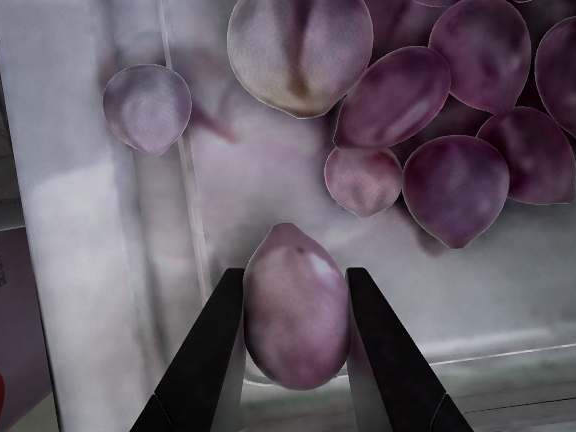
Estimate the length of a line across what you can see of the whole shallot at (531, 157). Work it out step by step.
Real size ≈ 2.6 cm
Edge pixels: (508, 112), (555, 203)
Size in the image = √((555 − 508)² + (203 − 112)²) = 102 px
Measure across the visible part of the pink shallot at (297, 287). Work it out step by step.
Real size ≈ 3.2 cm
Edge pixels: (297, 226), (297, 391)
Size in the image = 391 − 226 = 165 px
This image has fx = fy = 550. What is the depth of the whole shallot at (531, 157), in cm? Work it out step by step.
Distance from the camera = focal length × real size ÷ size in the image = 550 × 2.6 ÷ 102 = 14.0 cm
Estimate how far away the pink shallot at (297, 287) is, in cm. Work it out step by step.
Distance from the camera = focal length × real size ÷ size in the image = 550 × 3.2 ÷ 165 = 10.7 cm
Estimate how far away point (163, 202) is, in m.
0.157
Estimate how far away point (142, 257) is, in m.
0.156
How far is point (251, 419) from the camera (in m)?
0.160
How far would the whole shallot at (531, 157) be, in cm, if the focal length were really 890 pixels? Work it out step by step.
Distance from the camera = focal length × real size ÷ size in the image = 890 × 2.6 ÷ 102 = 22.7 cm
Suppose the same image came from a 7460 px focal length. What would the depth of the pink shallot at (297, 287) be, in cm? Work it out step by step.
Distance from the camera = focal length × real size ÷ size in the image = 7460 × 3.2 ÷ 165 = 144.7 cm
